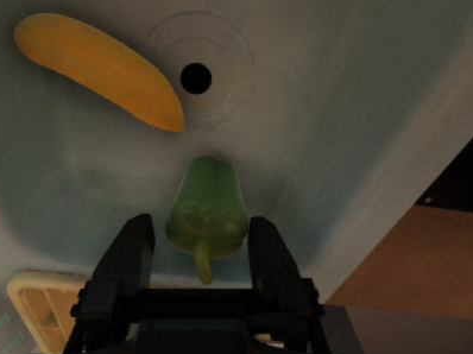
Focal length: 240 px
<question>Work out how far the gripper fingertips are from the banana at pixel (90, 68). (in mm)</question>
<answer>Roughly 96 millimetres.</answer>
